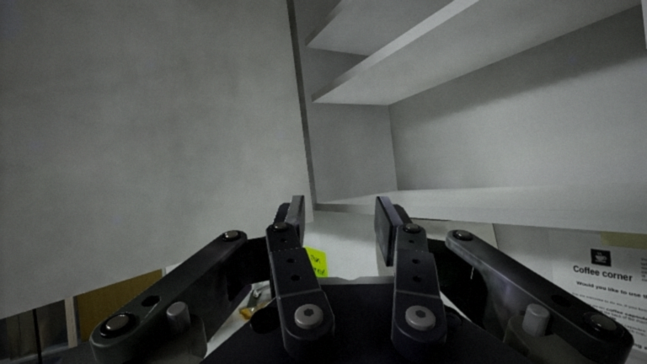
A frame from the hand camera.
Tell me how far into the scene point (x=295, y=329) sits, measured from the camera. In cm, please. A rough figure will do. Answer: 7 cm.
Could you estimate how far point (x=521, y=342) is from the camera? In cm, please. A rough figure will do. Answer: 8 cm.
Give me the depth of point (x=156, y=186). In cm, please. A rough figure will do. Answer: 41 cm.
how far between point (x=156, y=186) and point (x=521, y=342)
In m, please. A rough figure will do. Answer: 0.44 m.
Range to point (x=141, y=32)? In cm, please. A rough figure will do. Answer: 42 cm.
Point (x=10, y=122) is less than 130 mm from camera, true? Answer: Nope.
